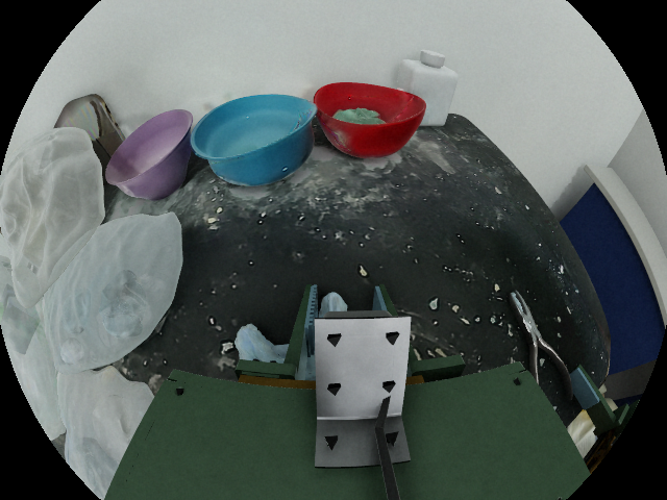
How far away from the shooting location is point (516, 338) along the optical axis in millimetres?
153

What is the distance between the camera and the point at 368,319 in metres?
0.062

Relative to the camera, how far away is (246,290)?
18.1cm

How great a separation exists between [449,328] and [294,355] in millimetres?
126

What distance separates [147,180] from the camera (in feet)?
0.638

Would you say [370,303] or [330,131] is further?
[330,131]

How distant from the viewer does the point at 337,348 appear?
62 mm

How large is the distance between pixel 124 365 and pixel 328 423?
212 millimetres

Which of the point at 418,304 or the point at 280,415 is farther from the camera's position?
the point at 418,304

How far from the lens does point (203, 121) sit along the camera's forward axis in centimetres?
20.1

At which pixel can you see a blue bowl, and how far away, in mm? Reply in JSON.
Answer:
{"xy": [236, 131], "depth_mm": 247}

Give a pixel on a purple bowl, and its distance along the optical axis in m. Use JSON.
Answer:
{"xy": [158, 145], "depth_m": 0.241}

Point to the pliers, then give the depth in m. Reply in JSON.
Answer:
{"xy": [530, 325], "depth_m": 0.149}

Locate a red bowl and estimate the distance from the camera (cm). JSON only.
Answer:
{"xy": [346, 95], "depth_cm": 27.0}

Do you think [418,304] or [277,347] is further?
[418,304]

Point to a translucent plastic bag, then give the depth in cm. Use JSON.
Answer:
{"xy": [147, 266], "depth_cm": 15.0}

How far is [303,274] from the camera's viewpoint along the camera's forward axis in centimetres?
18.8

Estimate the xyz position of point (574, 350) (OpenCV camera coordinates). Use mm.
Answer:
(253, 106, 136)

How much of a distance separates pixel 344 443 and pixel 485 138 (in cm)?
44.9

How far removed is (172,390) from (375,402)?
2.97 inches

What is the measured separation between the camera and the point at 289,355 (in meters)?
0.101

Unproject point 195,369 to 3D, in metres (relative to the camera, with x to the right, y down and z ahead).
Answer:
(-0.107, 0.093, 0.144)
